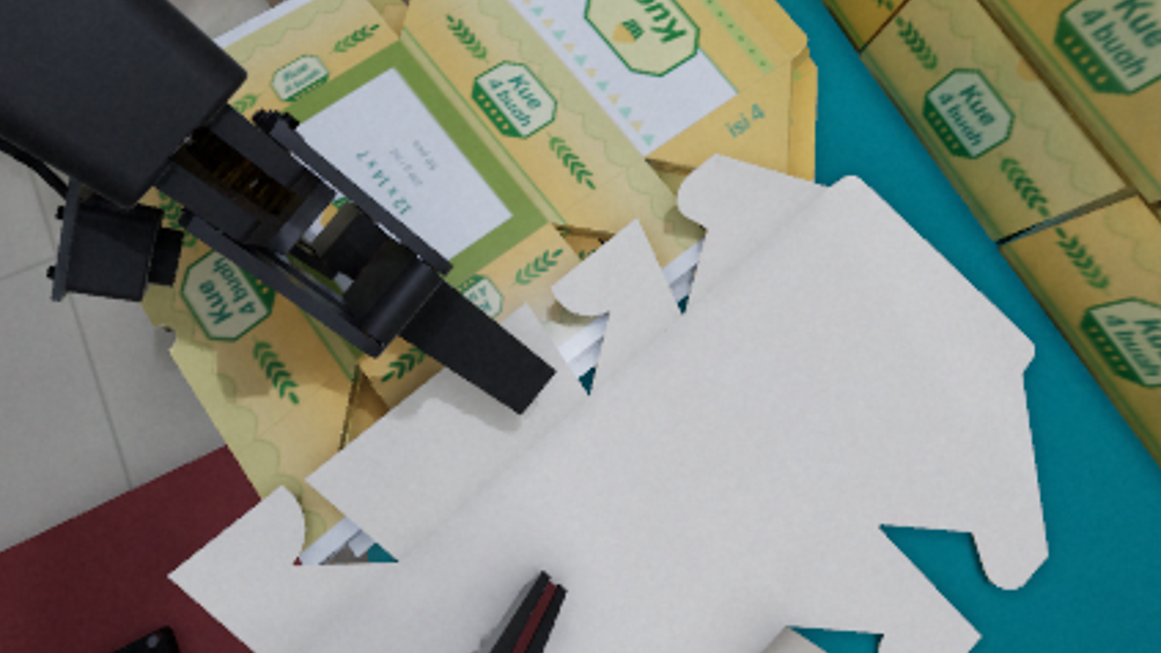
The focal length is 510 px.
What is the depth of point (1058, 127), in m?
0.247
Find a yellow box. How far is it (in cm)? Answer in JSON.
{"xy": [972, 100], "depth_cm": 27.5}
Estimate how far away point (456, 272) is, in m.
0.263
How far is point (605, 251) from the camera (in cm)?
24.0
